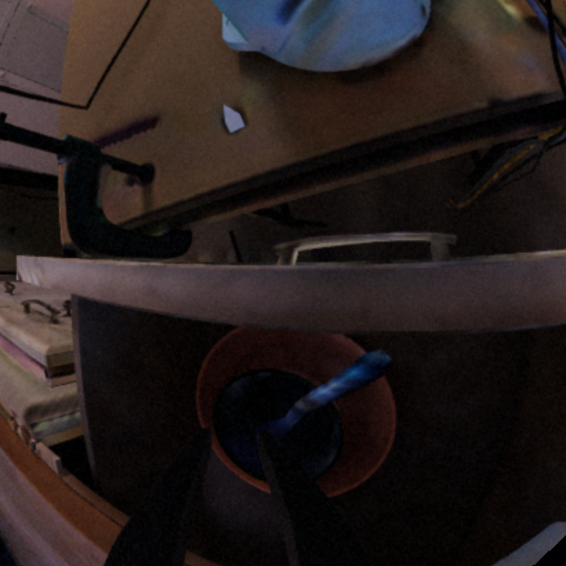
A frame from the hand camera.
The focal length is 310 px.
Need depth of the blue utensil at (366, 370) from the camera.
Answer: 20.1 centimetres
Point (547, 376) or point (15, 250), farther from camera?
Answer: point (15, 250)
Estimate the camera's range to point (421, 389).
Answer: 25.5 centimetres
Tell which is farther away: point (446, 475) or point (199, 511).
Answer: point (199, 511)
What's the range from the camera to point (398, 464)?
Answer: 26.4 centimetres
